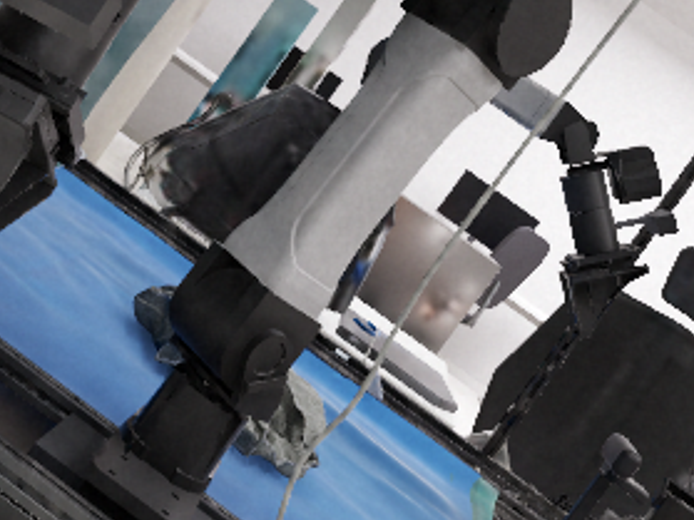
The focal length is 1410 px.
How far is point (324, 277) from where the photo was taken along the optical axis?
0.90 meters

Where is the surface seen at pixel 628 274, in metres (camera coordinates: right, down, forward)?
(0.354, 0.018, 1.811)

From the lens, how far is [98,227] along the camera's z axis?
1701 millimetres

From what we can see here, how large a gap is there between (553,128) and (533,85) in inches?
2.36

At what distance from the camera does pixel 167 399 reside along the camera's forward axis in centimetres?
91.9

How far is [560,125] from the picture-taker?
5.938 feet

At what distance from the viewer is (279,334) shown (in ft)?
2.91

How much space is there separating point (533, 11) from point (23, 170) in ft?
1.12

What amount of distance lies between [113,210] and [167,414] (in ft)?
3.05

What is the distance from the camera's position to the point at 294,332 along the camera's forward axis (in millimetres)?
904

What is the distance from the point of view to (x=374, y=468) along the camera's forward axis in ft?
5.04

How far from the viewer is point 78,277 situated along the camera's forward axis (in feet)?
4.59

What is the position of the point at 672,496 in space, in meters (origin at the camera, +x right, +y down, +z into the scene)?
(0.406, 0.294, 1.813)

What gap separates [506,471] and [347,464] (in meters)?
0.57

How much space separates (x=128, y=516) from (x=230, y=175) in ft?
5.58

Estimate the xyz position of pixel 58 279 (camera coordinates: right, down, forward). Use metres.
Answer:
(-0.274, 0.019, 1.329)

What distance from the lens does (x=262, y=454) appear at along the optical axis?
1.21 m

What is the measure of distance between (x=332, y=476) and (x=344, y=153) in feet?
1.88
